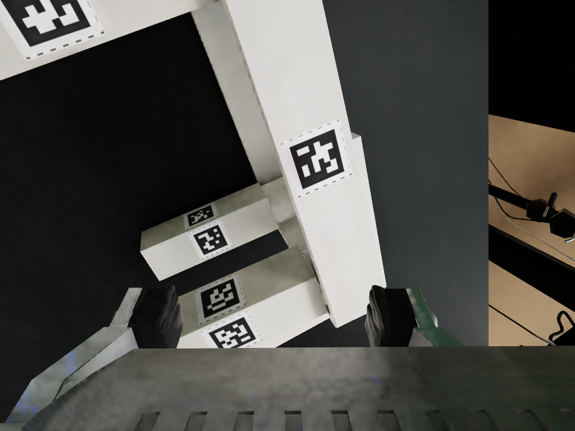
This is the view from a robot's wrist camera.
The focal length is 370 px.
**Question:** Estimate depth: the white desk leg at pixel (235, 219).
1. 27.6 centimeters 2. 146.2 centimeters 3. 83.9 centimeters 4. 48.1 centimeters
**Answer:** 1. 27.6 centimeters

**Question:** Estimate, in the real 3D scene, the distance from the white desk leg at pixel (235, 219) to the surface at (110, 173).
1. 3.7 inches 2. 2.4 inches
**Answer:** 1. 3.7 inches

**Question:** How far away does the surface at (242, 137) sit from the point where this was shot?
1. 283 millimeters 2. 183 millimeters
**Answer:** 1. 283 millimeters

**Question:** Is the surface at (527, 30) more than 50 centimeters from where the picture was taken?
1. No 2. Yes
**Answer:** 2. Yes

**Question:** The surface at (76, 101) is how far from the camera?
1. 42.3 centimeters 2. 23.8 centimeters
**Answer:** 2. 23.8 centimeters

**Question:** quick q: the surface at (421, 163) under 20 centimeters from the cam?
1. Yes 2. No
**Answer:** 2. No

